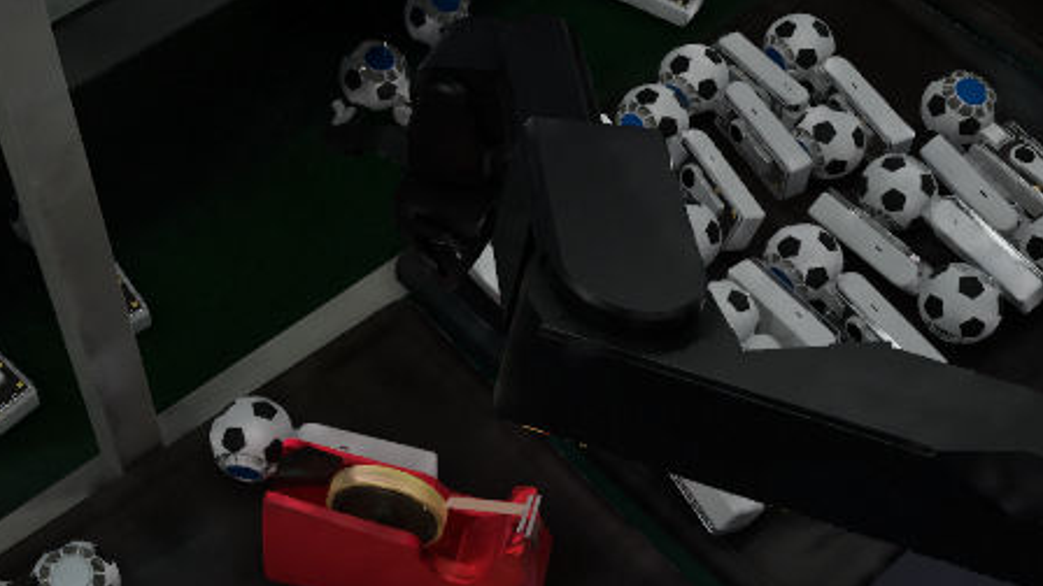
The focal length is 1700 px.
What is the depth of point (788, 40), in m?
1.529
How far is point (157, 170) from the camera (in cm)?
154.6
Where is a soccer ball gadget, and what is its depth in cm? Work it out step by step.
Pixel: (904, 189)
Endpoints: (869, 165), (1029, 311)
Span in pixels = sqrt((1029 - 869)^2 + (311 - 165)^2) = 217 px
Actual span: about 17.2 cm
Depth = focal length * actual span / span in pixels = 1700 * 17.2 / 217 = 134.7 cm
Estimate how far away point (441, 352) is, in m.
1.376
